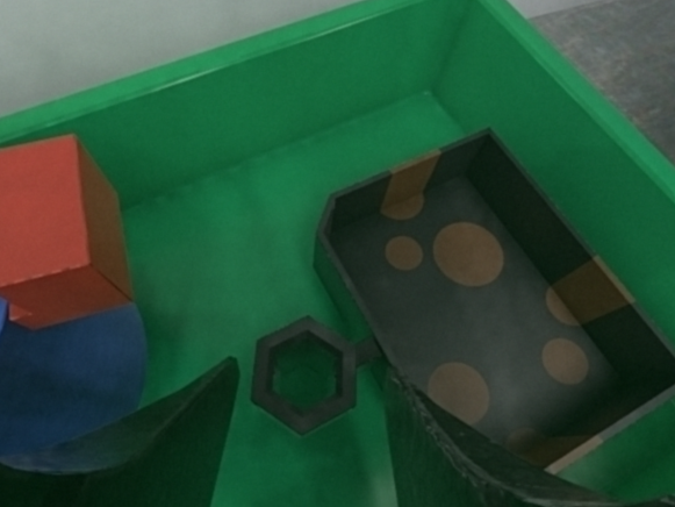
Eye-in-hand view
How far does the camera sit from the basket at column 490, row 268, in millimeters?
204 millimeters.
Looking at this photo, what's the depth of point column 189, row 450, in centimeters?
9.4 centimeters.
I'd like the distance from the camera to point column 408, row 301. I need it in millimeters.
193 millimeters.
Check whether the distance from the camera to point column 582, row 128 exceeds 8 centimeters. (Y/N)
Y.
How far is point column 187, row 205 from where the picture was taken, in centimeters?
20.9 centimeters.
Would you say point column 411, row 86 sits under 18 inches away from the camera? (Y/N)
Y.
